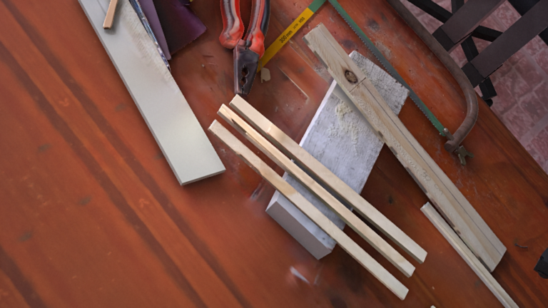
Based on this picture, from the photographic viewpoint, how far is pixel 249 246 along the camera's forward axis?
0.877 metres

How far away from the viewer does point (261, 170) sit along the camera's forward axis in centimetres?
88.5

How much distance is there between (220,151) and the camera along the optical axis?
91.9 centimetres

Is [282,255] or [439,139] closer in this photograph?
[282,255]

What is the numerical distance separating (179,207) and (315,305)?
19.4 cm

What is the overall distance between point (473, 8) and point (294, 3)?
1.846 feet

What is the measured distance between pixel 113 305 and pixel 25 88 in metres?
0.264

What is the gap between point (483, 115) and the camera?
115.0 cm

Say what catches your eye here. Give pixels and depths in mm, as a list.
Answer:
- long plank (134, 48): 914 mm
- wooden strip (480, 268): 1000 mm
- wooden board (372, 107): 999 mm
- dark purple sheet (173, 28): 968 mm

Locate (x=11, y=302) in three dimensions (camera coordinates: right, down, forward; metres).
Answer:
(-0.255, 0.144, 0.736)

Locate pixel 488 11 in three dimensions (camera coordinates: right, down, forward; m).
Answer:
(0.420, -0.279, 1.486)

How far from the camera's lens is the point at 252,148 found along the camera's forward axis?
3.087 ft

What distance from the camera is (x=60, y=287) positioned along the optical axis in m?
0.763

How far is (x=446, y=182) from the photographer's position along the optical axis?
1.021 meters

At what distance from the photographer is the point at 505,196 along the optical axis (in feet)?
3.576

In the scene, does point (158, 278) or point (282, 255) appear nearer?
point (158, 278)

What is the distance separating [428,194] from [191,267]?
0.345 metres

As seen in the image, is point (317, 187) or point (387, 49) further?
point (387, 49)
